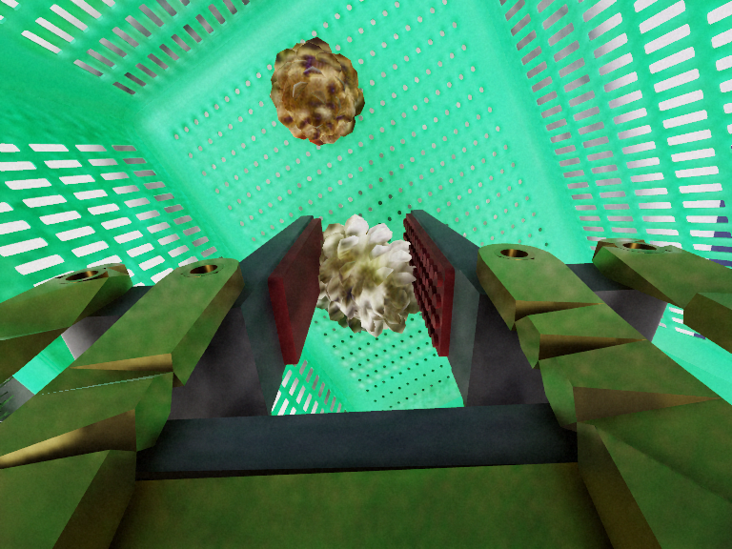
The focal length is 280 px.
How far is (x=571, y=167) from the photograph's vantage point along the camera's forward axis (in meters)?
0.160

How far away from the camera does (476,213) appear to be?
0.599 ft

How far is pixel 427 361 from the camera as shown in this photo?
8.47 inches

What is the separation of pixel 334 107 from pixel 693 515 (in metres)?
0.163

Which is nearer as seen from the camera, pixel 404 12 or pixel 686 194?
pixel 686 194

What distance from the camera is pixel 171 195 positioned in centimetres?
17.6

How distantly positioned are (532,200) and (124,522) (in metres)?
0.213

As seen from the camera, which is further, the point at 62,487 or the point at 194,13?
the point at 194,13

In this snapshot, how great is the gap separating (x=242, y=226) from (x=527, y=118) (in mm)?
182

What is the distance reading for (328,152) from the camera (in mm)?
169

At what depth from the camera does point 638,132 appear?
0.174 metres

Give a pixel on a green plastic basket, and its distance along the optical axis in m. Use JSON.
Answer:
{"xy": [31, 96], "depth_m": 0.119}

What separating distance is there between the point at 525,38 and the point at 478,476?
0.214 metres

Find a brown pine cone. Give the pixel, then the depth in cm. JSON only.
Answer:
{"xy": [326, 78], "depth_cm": 13.6}

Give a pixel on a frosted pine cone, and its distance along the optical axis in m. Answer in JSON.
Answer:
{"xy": [381, 301], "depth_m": 0.082}

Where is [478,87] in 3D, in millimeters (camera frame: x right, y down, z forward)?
(64, -106, 161)

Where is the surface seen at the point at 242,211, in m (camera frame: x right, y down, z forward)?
(-0.077, -0.039, 0.177)

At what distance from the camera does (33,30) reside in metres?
0.104

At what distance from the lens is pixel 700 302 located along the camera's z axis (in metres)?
0.031

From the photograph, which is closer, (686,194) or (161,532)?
(161,532)
